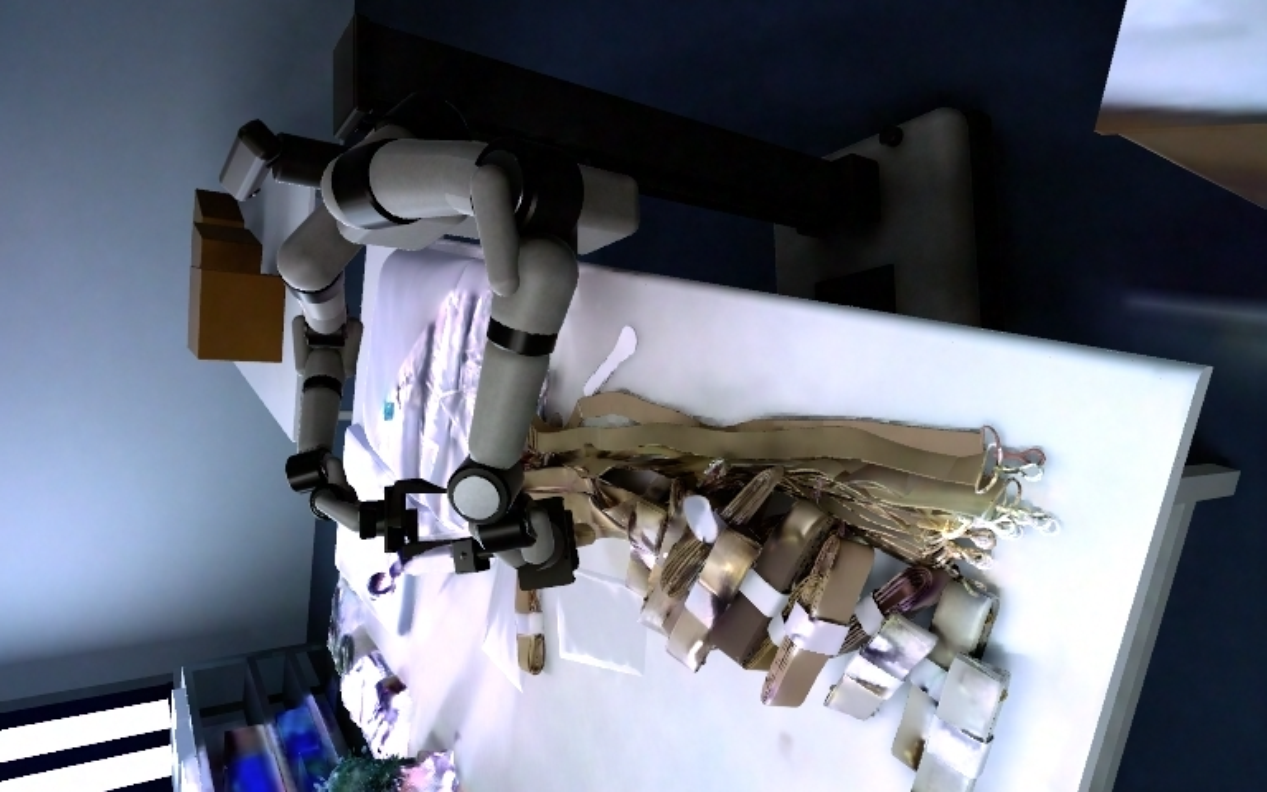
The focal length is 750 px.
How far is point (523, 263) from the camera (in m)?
0.638
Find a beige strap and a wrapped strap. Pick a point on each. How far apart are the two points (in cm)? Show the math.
Beige strap: at (843, 441), depth ~ 83.6 cm
Wrapped strap: at (792, 553), depth ~ 78.0 cm
Gap in the image plane ~ 13.3 cm
Depth gap = 83.6 - 78.0 = 5.6 cm
Total distance = sqrt(gap in the image plane**2 + depth gap**2) = sqrt(13.3**2 + 5.6**2) = 14.4 cm
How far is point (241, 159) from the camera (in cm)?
86.6
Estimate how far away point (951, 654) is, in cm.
71.7
